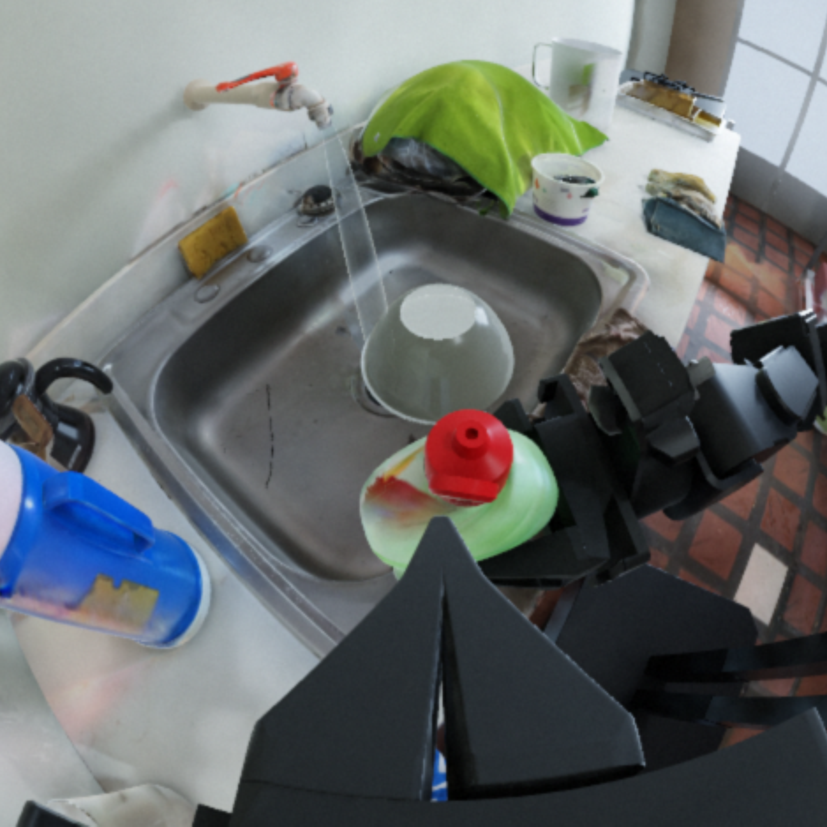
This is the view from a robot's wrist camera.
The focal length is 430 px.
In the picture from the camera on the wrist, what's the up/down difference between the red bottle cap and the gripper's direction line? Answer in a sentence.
Viewed through the wrist-mounted camera, the red bottle cap is displaced vertically from the gripper's boresight by 0.9 cm up.

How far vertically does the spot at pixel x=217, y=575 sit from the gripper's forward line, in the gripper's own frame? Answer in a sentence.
On the wrist cam picture, the spot at pixel x=217, y=575 is away from where the fingers aim, vertically, by 22.8 cm down.

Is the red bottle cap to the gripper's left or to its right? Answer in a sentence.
Compared with the jaws, the red bottle cap is off to the right.

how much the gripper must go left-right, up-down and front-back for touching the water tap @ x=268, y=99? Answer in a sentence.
Relative to the gripper's fingertips, the water tap @ x=268, y=99 is positioned 16.8 cm left, 19.9 cm up and 36.6 cm forward.

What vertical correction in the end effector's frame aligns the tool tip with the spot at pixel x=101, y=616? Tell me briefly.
The gripper should go 15.3 cm down.

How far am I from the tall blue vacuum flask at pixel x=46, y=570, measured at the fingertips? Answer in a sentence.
Right now, the tall blue vacuum flask is 23.0 cm from the gripper tips.

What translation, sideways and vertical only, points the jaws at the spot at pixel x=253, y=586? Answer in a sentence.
Relative to where the gripper currently aims, the spot at pixel x=253, y=586 lies 15.3 cm left and 22.7 cm down.

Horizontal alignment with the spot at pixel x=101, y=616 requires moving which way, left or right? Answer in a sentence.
With the gripper as reference, the spot at pixel x=101, y=616 sits to the left.

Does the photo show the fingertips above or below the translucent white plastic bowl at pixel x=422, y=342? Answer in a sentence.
The fingertips appear below the translucent white plastic bowl at pixel x=422, y=342 in the photo.

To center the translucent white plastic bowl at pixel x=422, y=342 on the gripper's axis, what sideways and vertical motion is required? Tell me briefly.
The gripper should go 0.9 cm left and 9.6 cm down.

